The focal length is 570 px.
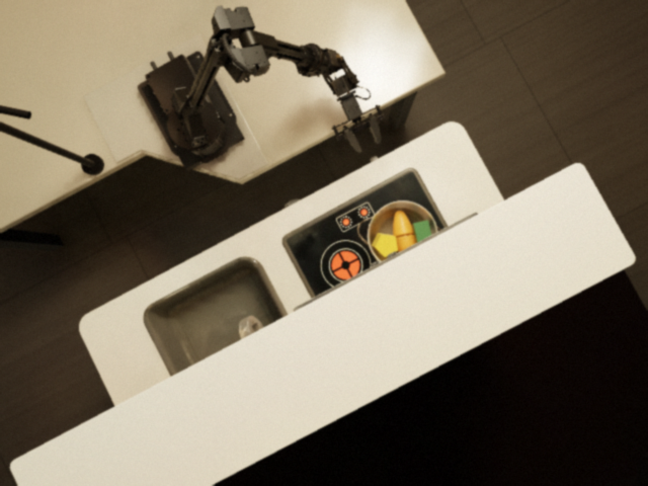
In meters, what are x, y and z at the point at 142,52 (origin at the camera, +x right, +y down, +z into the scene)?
(-0.383, -0.402, 1.195)

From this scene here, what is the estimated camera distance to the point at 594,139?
1.576 metres

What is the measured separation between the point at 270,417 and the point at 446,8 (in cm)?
136.7

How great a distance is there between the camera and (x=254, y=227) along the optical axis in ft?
3.423

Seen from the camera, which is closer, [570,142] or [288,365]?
[288,365]

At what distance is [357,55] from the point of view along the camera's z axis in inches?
46.30

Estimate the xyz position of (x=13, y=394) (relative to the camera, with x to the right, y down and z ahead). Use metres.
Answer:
(-0.880, 0.429, 1.609)

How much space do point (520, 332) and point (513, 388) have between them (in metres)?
0.152

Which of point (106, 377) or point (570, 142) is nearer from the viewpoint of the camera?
point (106, 377)

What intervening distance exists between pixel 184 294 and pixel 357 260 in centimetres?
33.1

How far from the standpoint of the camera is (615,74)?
5.192 feet

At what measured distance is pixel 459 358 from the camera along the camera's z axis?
5.107ft

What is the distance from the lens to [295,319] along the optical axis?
63.3cm

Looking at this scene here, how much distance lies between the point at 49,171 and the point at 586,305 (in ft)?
4.531

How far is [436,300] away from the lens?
24.69 inches

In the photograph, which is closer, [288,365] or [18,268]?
[288,365]

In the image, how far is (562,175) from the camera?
2.061 ft
